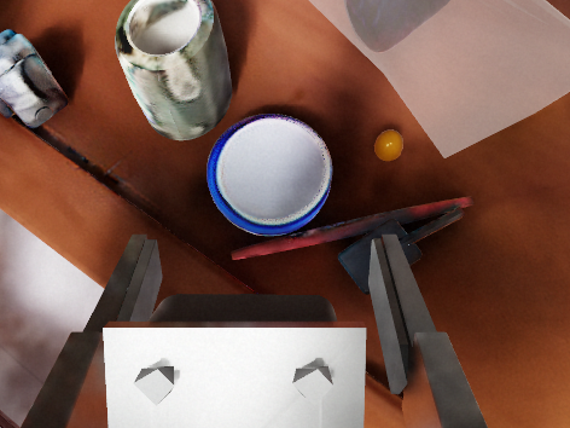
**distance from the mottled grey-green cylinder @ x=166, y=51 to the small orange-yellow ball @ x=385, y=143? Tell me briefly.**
Around 3.5 inches, point to point.

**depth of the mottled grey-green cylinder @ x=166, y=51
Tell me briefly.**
Around 8.2 inches.

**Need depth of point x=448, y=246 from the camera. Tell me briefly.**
Approximately 8.1 inches.

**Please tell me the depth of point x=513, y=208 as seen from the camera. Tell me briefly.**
Around 8.2 inches.

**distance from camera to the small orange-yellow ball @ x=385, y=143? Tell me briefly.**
Approximately 8.1 inches.

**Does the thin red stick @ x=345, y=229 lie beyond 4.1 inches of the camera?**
Yes.

